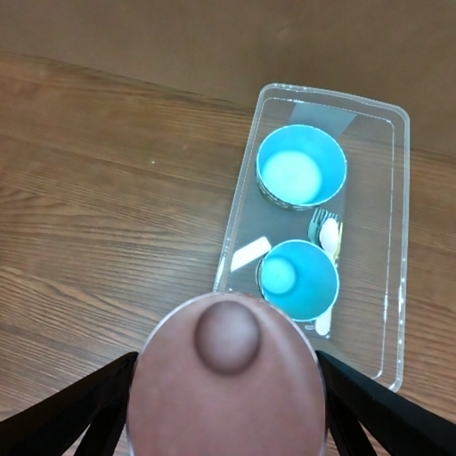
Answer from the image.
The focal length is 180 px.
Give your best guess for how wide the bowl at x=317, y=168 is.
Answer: Around 0.119 meters.
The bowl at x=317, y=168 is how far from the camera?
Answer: Around 0.289 meters.
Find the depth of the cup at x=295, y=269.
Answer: Around 0.257 meters.
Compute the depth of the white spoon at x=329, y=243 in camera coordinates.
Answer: Around 0.271 meters.
